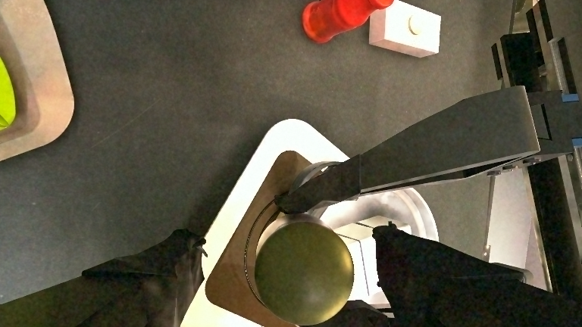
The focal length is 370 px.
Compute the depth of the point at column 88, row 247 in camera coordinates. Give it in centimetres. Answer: 22.5 centimeters
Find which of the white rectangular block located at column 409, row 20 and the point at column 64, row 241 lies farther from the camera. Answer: the white rectangular block located at column 409, row 20
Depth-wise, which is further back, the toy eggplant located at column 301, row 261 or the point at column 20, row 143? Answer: the point at column 20, row 143
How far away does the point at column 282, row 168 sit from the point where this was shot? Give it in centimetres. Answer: 25.3 centimeters
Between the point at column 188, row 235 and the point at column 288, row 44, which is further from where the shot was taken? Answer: the point at column 288, row 44
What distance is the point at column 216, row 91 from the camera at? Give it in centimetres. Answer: 26.3 centimeters
